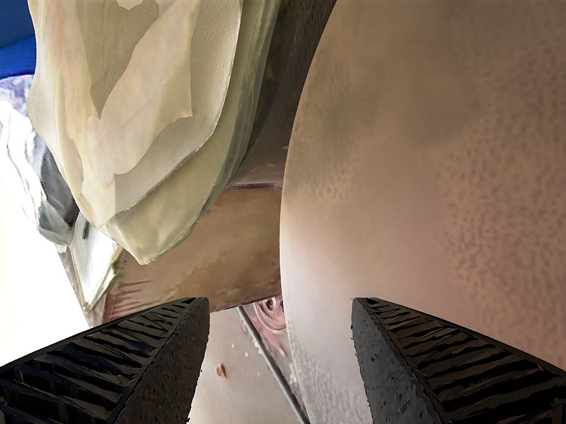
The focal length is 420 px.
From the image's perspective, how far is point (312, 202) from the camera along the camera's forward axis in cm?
20.4

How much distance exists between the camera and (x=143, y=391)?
6.4 centimetres

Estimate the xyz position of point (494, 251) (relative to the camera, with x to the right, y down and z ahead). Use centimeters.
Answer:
(7.1, 1.3, 13.9)

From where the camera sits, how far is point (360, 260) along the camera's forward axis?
0.18m

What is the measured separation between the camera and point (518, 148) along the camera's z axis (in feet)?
0.43

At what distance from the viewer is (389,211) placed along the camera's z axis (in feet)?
0.56

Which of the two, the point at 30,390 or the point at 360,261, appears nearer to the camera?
the point at 30,390

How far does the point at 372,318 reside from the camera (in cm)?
8.9

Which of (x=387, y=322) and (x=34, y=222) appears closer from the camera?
(x=387, y=322)

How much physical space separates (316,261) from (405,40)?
0.345 ft

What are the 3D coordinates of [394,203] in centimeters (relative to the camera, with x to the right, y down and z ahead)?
(4.5, -0.3, 16.7)

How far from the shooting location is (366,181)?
177mm

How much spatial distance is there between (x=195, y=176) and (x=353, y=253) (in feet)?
0.41

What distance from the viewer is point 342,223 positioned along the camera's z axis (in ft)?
0.62

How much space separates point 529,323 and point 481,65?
0.09m

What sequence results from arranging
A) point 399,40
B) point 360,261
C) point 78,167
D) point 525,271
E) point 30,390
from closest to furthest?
point 30,390 < point 525,271 < point 399,40 < point 360,261 < point 78,167

